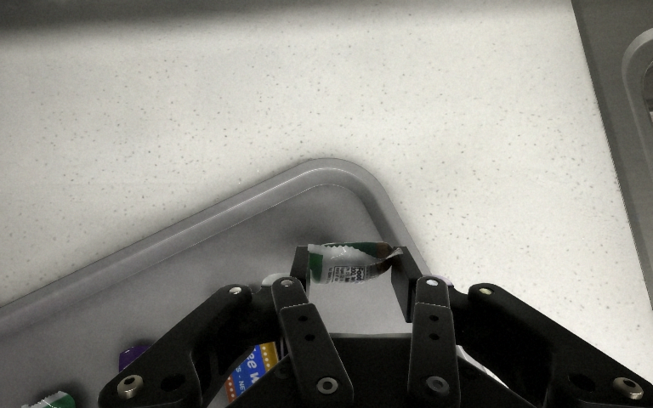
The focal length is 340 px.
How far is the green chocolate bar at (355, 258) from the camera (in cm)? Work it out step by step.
Actual span ~ 2.2 cm
Edge pixels: (355, 242), (357, 283)
Apparent span = sqrt((357 - 355)**2 + (283 - 242)**2) = 41 px
Distance = focal length * actual span / apparent span = 340 * 2.2 / 41 = 18.2 cm
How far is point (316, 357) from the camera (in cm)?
8.8
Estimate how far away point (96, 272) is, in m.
0.28
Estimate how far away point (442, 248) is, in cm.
30.0
